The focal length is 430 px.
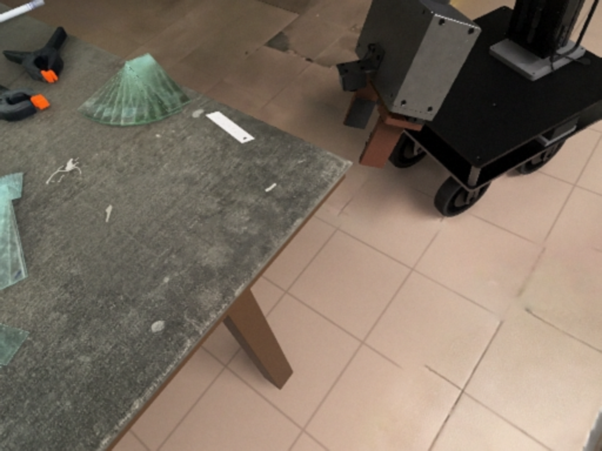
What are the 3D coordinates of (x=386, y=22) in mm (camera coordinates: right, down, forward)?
(81, -192, 405)

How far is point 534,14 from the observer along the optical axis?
3.707ft

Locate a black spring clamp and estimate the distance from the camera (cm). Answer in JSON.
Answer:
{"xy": [49, 69], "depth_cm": 75.5}

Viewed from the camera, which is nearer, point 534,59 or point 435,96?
point 435,96

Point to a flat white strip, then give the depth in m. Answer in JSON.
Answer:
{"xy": [228, 123], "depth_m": 0.638}

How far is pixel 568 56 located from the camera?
3.769 feet

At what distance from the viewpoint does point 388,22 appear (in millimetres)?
400

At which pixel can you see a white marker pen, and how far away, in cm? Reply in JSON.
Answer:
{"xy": [26, 7], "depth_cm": 92.8}

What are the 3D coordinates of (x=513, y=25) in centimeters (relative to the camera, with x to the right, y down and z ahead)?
(57.7, -54.5, 116.1)

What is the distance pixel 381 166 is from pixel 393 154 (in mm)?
1002

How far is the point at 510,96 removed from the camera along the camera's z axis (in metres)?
1.123

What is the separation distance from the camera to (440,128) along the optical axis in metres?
1.093

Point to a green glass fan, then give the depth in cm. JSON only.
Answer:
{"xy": [136, 105], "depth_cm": 67.5}

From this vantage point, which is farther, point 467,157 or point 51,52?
point 467,157

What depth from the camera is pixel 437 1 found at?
36.6 cm

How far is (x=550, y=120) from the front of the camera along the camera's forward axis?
1.060m

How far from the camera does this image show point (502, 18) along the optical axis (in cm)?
131.9

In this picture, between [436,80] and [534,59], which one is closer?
[436,80]

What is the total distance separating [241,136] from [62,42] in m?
0.479

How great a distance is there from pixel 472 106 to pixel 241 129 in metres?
0.751

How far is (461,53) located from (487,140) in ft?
2.557
